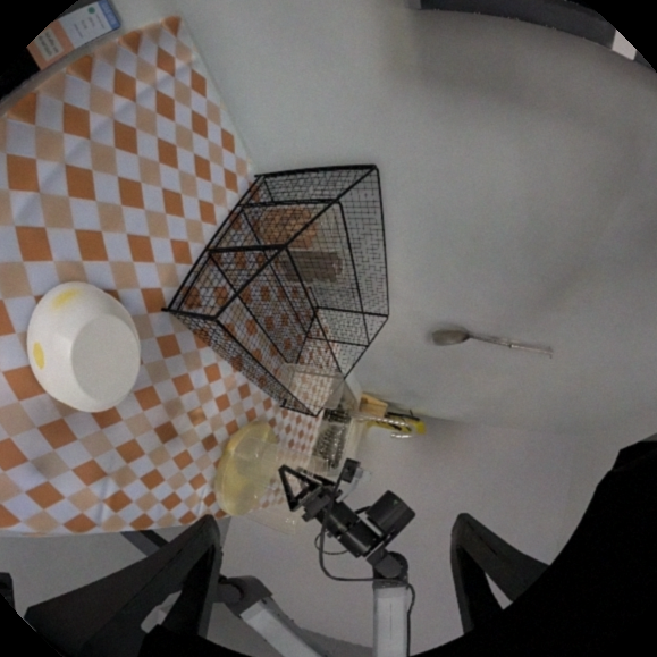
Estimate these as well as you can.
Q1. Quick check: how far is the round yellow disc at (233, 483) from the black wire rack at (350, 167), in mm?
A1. Estimated: 589 mm.

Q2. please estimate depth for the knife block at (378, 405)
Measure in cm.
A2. 170.5 cm, roughly.

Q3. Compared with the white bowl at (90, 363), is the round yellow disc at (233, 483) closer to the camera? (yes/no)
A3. no

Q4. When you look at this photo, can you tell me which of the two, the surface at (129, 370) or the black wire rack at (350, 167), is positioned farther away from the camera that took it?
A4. I'd go with the black wire rack at (350, 167).

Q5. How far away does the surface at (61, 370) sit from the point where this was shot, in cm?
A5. Approximately 15.5 cm.

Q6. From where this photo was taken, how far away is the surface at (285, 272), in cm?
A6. The surface at (285, 272) sits about 52.9 cm away.

